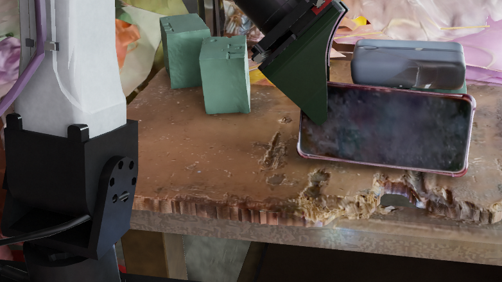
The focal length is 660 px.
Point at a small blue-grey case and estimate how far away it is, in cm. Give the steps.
Location: (417, 66)
Edges: (351, 61), (465, 66)
Apparent span = √((465 − 351)² + (66 − 61)²) = 114 px
Physical span ≈ 11.3 cm
Depth = focal length × physical span ÷ apparent span = 660 × 11.3 ÷ 114 = 65.4 cm
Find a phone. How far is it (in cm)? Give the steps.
Location: (440, 147)
Edges: (299, 115), (470, 136)
Apparent span = √((470 − 299)² + (136 − 115)²) = 172 px
Physical span ≈ 17.1 cm
Depth = focal length × physical span ÷ apparent span = 660 × 17.1 ÷ 172 = 65.6 cm
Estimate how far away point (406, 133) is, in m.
0.655
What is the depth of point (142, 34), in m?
0.972
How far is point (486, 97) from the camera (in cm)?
82.7
